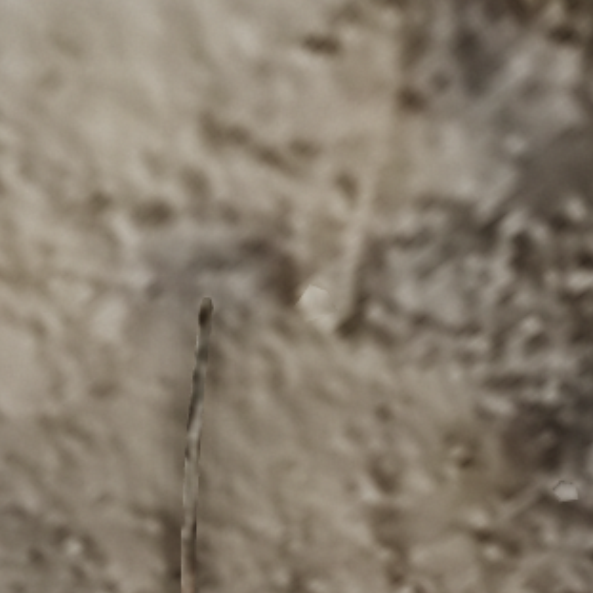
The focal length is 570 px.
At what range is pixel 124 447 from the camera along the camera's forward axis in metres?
0.12

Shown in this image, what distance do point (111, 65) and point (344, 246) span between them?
55 mm

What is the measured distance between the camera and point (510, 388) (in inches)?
4.99

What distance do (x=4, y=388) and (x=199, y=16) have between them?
0.269 ft

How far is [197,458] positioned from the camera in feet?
0.38

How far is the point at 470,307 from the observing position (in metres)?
0.12

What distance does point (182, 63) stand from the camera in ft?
0.33

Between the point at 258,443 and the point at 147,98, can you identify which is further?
the point at 258,443

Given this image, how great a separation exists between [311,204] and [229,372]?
38 mm

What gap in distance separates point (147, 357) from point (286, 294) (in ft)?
0.10

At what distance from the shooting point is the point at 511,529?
136mm

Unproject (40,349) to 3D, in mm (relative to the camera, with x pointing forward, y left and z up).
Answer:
(109, 52, -11)

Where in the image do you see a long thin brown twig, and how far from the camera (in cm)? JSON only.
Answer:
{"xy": [204, 327], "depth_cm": 11.0}

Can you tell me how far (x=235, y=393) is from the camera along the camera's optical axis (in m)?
0.12

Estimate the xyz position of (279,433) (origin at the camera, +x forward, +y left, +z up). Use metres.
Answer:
(0.122, 0.005, -0.029)

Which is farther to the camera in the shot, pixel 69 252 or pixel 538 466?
pixel 538 466

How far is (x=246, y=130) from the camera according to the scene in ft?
0.34
